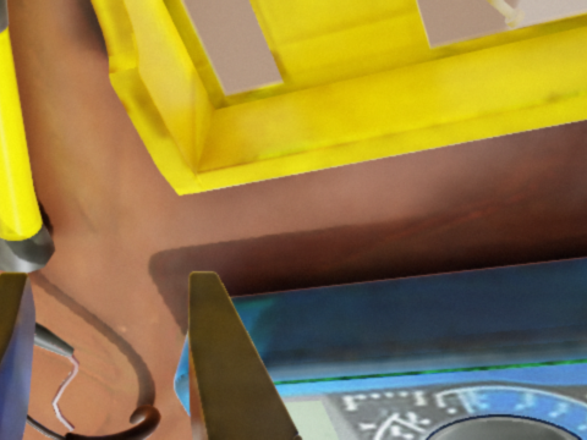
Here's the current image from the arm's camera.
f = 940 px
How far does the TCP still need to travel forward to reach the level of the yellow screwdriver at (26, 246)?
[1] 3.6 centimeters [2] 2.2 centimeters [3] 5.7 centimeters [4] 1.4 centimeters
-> 1
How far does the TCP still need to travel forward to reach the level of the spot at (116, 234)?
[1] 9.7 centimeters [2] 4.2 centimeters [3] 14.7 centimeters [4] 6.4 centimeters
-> 2
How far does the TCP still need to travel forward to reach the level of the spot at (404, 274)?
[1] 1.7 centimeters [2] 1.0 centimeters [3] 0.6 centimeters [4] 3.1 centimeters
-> 4
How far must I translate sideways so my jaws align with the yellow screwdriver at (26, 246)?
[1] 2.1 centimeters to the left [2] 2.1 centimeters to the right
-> 1
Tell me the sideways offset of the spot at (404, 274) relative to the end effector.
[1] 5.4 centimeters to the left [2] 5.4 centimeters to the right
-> 2
